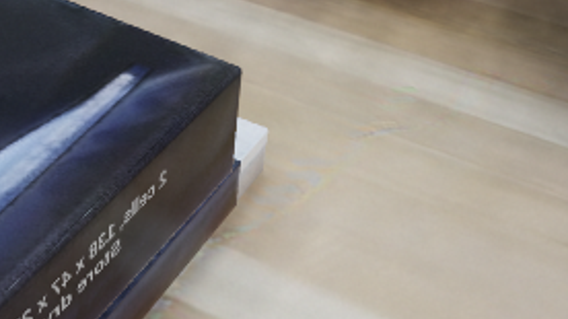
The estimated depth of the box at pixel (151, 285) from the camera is 23.4 centimeters.
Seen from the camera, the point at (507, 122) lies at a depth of 32.6 centimeters.
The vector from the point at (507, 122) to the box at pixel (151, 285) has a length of 15.7 centimeters.
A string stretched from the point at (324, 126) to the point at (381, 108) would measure 2.6 centimeters.
